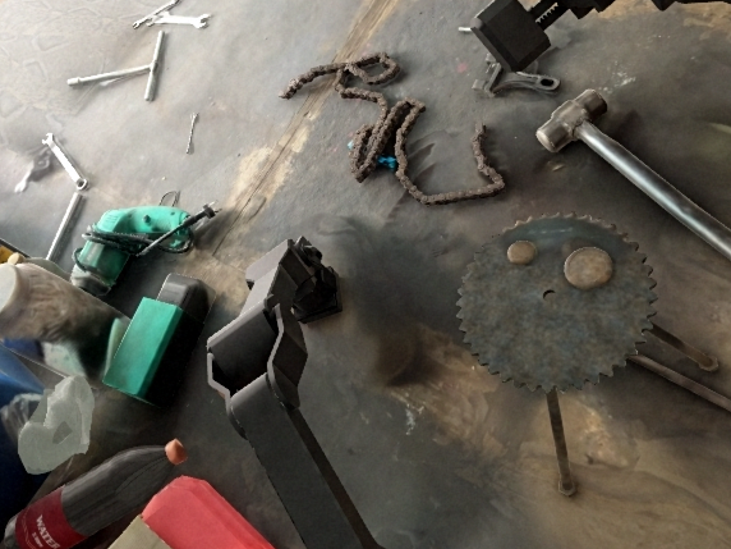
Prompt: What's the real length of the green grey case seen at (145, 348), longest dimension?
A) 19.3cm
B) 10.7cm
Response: A

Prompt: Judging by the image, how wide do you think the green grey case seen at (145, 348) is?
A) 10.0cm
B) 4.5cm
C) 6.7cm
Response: A

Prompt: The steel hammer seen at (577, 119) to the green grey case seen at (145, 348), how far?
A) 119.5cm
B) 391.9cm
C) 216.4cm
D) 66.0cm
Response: D

